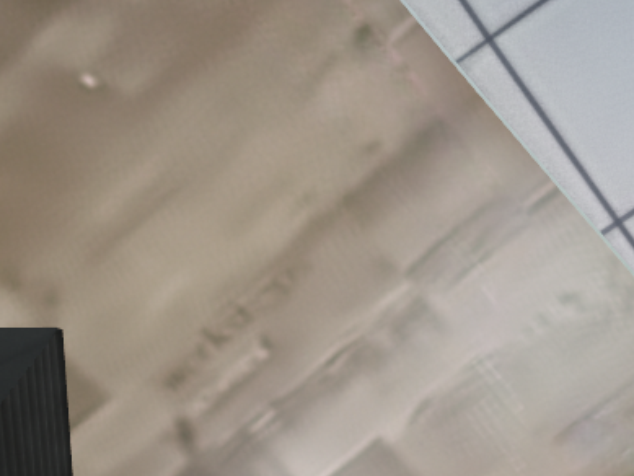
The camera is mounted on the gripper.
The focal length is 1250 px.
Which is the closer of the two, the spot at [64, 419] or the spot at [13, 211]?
It's the spot at [64, 419].
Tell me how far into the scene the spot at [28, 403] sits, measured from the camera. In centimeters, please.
Its depth is about 8.8 cm.
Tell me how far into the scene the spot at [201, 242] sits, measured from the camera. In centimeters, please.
I'd estimate 117.6 cm.
